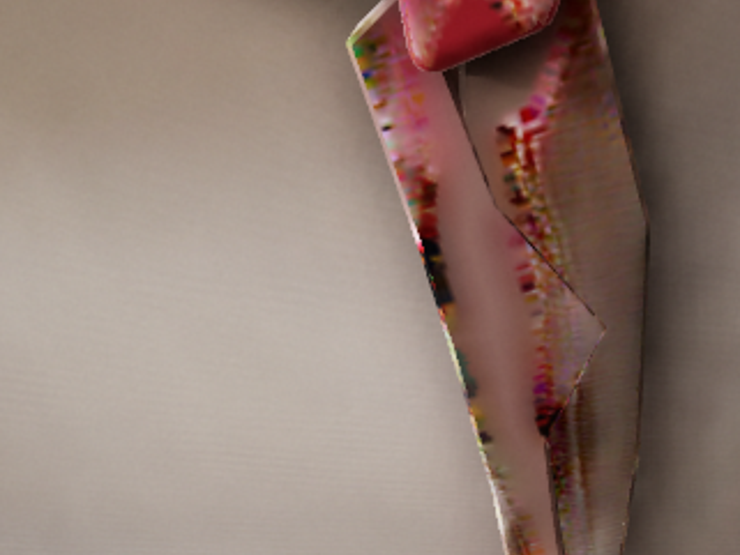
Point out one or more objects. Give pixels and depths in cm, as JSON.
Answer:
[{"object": "red handled pliers", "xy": [533, 84], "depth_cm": 11.2}]

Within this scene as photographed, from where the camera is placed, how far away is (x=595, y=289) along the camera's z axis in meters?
0.122

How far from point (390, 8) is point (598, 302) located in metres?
0.046

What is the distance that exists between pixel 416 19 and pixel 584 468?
0.070 metres

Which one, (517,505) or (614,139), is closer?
(614,139)

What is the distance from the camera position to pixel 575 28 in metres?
0.108

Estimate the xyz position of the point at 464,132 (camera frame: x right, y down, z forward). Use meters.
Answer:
(0.012, -0.018, 0.115)

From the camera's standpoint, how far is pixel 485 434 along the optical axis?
0.134 metres

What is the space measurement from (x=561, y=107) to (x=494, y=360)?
0.119 feet

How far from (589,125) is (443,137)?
0.70 inches

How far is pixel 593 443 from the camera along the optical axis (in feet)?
0.435

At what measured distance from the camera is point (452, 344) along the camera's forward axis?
128 millimetres

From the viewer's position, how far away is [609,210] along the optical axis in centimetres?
11.7

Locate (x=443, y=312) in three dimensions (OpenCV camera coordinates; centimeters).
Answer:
(1.0, 0.5, 12.6)

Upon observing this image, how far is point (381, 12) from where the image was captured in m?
0.110

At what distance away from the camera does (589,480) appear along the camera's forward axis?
0.136m
